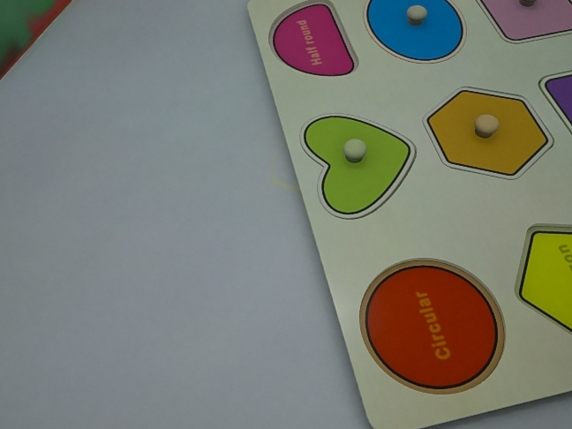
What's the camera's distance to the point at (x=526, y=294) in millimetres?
248

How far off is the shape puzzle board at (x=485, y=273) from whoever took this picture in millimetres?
252

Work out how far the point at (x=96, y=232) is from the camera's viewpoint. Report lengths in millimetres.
284

